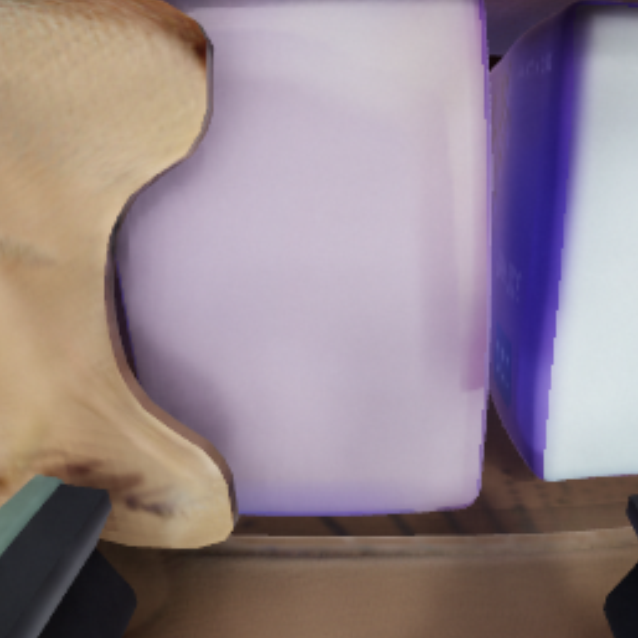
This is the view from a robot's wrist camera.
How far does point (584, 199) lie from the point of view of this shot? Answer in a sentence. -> From the lens, point (584, 199) is about 10.4 centimetres away.
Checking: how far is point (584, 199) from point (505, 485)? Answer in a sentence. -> The real-world distance between point (584, 199) and point (505, 485) is approximately 6.8 centimetres.
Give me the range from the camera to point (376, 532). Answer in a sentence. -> Point (376, 532) sits 12.2 centimetres from the camera.
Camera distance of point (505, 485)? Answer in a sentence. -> Measured from the camera, point (505, 485) is 13.6 centimetres away.
